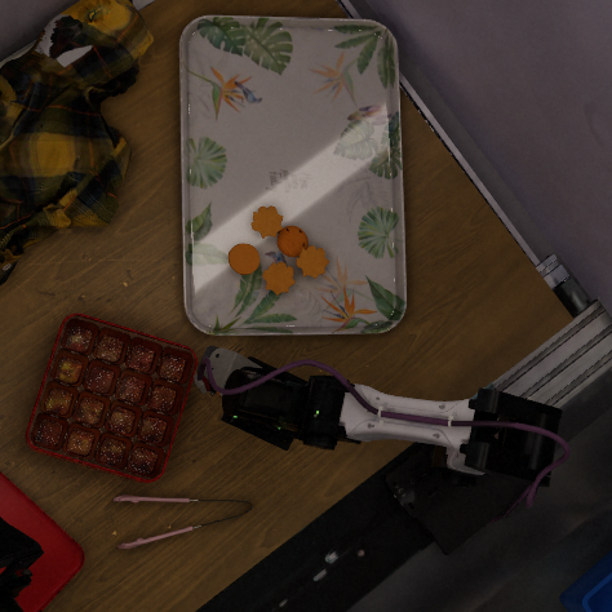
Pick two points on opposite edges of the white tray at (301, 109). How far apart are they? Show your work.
Physical size ≈ 44.8 cm
Opposite edges: (289, 16), (295, 335)
Size in the image = √((295 − 289)² + (335 − 16)²) = 319 px
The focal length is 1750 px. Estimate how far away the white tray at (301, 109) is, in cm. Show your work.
Depth = focal length × physical size / size in the image = 1750 × 44.8 / 319 = 245.8 cm
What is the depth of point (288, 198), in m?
2.423
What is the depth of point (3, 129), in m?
2.236
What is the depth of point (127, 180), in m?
2.383
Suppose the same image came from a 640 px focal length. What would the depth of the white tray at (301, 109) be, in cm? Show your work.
Depth = focal length × physical size / size in the image = 640 × 44.8 / 319 = 89.9 cm
